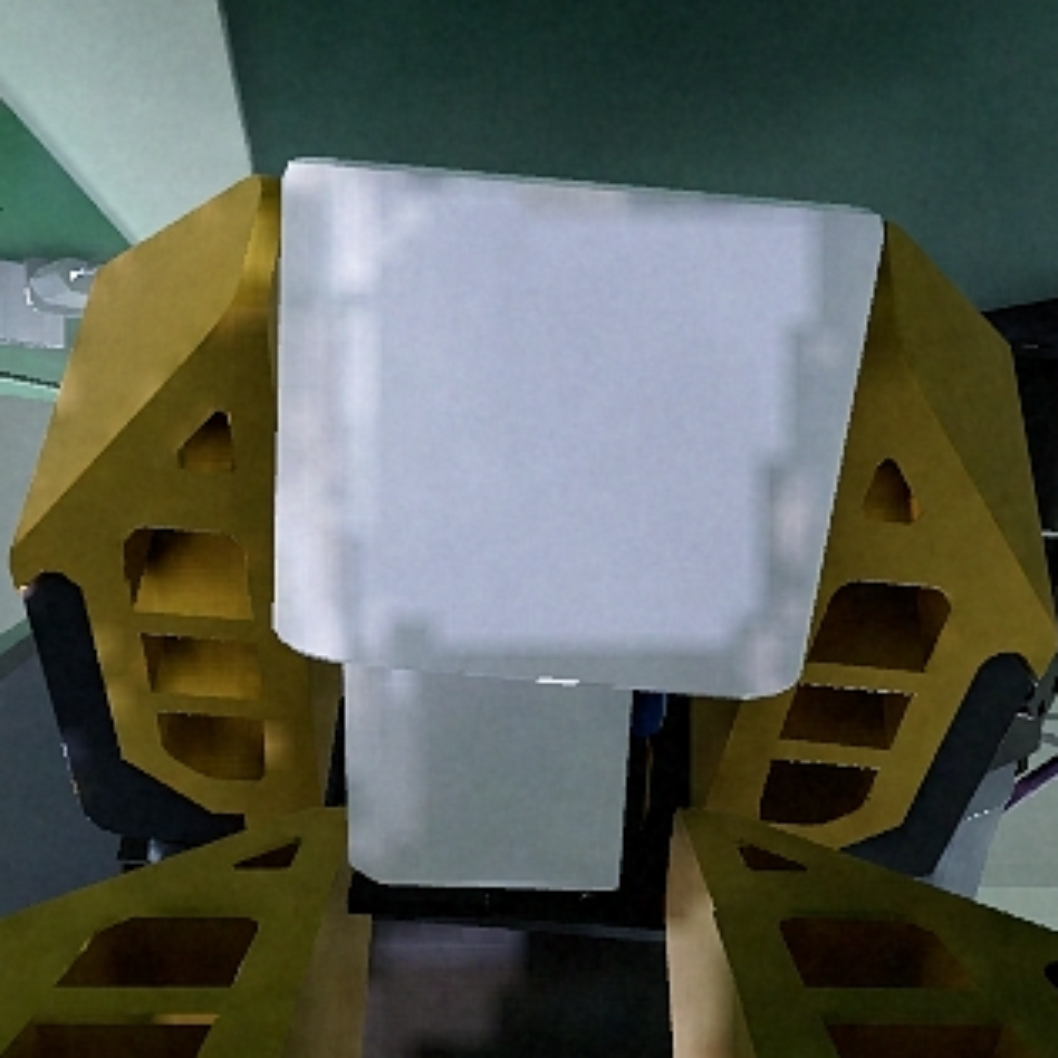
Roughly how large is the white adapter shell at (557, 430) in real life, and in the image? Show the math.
True span ≈ 3.6 cm
Endpoints: (278, 405), (840, 456)
Span in the image = √((840 - 278)² + (456 - 405)²) = 564 px
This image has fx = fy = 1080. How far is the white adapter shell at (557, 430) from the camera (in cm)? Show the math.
Depth = focal length · true span / span in the image = 1080 · 3.6 / 564 = 6.9 cm
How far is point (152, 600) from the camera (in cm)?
9.7
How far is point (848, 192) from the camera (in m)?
0.215
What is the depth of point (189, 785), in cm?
11.3
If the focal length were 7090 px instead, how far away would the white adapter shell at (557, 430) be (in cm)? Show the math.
Depth = focal length · true span / span in the image = 7090 · 3.6 / 564 = 45.3 cm
